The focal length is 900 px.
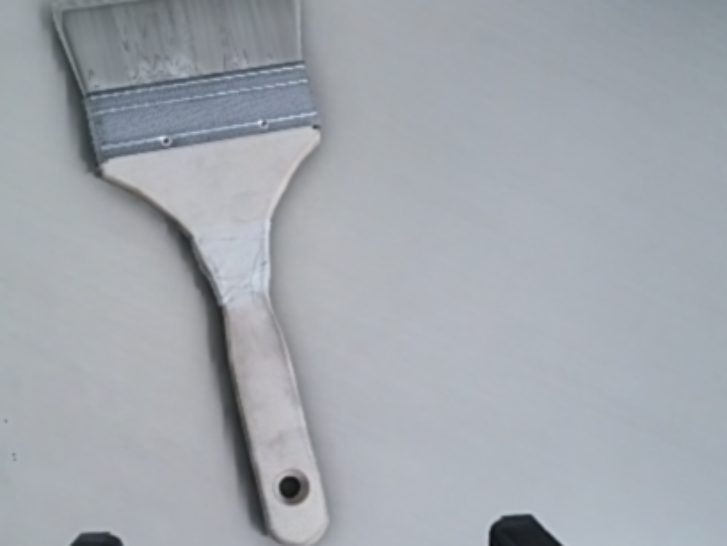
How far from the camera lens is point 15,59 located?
1.196 ft

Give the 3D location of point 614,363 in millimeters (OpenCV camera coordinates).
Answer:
(106, 40, 395)

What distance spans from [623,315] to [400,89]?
0.450 feet

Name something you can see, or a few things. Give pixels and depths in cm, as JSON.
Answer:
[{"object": "paint brush", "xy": [201, 57], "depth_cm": 37.2}]

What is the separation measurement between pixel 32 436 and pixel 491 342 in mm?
191

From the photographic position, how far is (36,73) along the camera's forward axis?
1.198 ft

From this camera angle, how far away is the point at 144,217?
36.1 centimetres

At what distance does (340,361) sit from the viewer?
14.40 inches

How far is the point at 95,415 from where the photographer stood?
33.7cm

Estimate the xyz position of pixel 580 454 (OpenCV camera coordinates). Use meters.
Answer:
(0.090, 0.076, 0.381)

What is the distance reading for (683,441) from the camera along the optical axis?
1.292ft

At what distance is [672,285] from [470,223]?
0.311 ft

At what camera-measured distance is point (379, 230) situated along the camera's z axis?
38.4 centimetres

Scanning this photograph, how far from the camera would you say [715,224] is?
42.4 centimetres

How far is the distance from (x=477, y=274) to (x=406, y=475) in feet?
0.30
